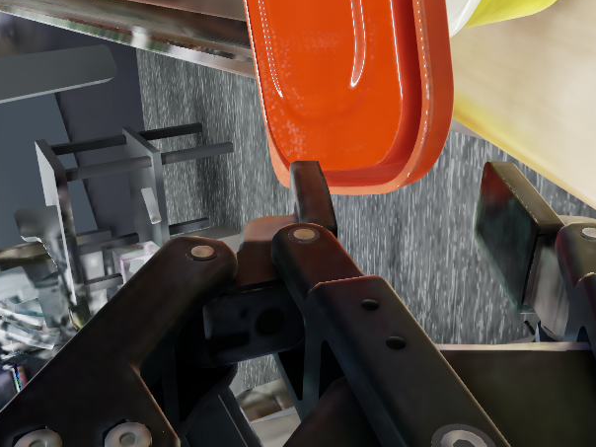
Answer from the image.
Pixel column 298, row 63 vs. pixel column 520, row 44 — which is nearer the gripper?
Pixel column 298, row 63
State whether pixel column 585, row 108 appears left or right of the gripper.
Right
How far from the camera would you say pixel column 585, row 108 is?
~245 mm
